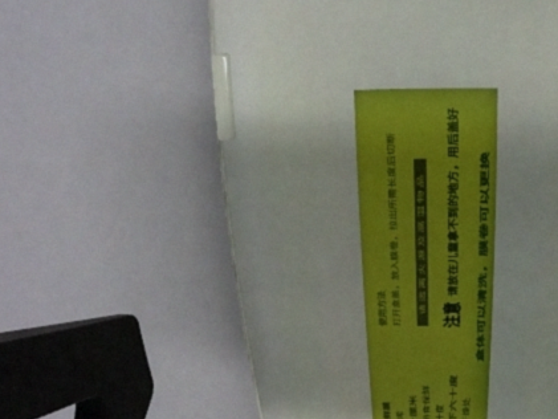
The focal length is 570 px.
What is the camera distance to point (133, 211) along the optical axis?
163mm

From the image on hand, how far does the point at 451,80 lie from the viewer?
105 mm

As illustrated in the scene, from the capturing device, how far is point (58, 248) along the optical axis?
0.570ft

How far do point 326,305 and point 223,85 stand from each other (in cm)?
5.2

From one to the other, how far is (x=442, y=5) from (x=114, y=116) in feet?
0.310

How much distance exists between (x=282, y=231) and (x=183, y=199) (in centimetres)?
4.5

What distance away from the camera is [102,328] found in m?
0.077

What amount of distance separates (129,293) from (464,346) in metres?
0.101

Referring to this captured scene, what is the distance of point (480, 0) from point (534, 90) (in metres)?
0.021

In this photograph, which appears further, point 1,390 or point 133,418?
point 133,418

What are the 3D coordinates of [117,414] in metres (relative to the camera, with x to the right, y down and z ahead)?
(-0.025, 0.029, 0.079)

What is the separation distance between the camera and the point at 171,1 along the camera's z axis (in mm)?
142

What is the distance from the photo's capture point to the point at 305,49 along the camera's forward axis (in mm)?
110

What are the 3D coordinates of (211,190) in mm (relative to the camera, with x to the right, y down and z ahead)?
(-18, -5, 155)

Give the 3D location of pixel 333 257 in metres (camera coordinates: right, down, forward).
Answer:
(0.012, 0.010, 0.122)

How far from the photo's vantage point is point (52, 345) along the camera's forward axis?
6.6cm

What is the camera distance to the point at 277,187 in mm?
120

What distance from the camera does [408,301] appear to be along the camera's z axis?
121mm

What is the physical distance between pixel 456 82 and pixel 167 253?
0.316 ft
